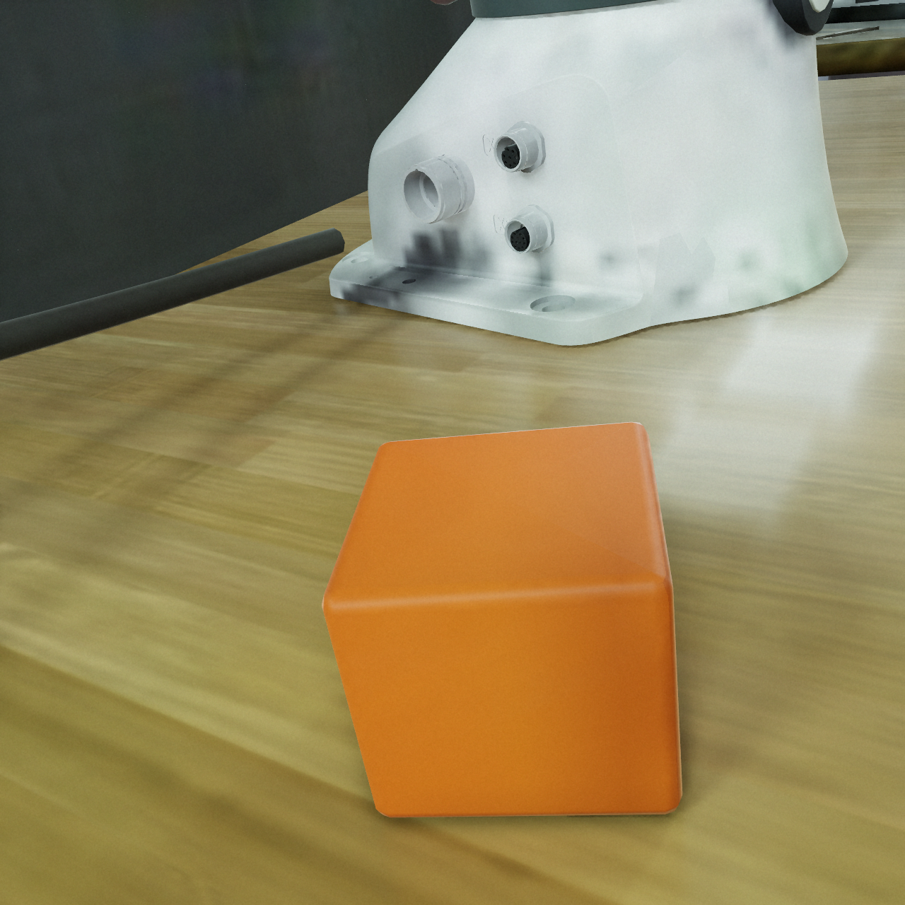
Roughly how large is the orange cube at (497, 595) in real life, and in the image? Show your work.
Physical size: about 6.6 cm
Edges: (490, 433), (507, 815)
Size in pixels = sqrt((507 - 490)^2 + (815 - 433)^2) = 382 px
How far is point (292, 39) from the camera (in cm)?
63.6
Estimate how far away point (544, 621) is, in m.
0.134
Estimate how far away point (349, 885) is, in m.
0.150
